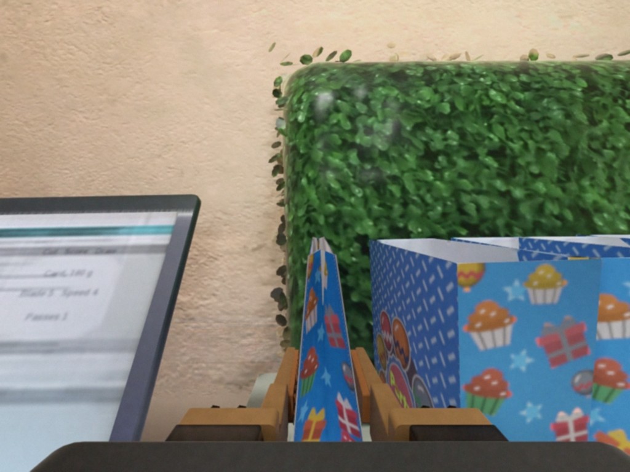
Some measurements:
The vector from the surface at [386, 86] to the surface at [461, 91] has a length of 74 millimetres.
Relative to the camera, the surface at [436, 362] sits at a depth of 106 millimetres.
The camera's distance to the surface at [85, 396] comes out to 99 millimetres.
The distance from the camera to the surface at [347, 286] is 240 millimetres.
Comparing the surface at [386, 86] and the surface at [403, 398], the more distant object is the surface at [386, 86].
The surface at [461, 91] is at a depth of 245 millimetres.
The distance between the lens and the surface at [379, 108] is 245 millimetres.
